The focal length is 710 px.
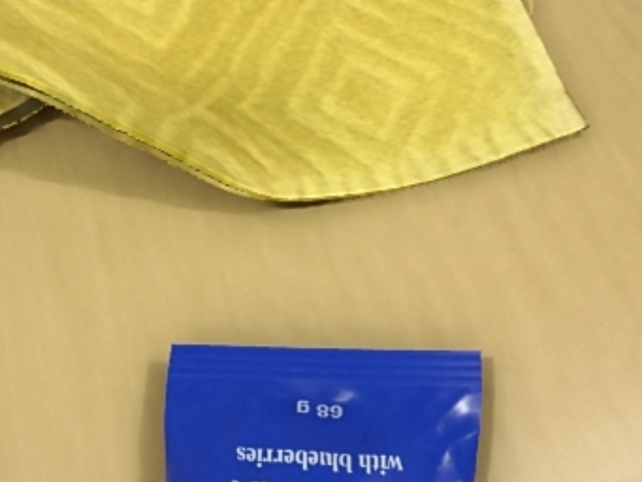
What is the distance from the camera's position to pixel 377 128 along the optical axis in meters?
0.208

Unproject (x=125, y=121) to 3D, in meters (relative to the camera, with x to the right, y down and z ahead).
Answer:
(-0.049, -0.030, 0.176)

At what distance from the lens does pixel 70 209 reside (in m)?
0.192

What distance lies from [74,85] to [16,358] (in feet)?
0.230

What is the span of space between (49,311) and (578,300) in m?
0.139

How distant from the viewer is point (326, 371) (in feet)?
0.527

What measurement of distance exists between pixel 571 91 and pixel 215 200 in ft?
0.375

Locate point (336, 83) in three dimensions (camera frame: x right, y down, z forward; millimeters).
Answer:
(4, -46, 213)

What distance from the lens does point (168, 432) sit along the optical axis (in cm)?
15.2

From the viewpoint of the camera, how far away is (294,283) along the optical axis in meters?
0.187

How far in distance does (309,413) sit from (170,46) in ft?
0.371

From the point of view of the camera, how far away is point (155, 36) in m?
0.204

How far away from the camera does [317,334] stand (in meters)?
0.180

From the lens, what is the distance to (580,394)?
178 mm
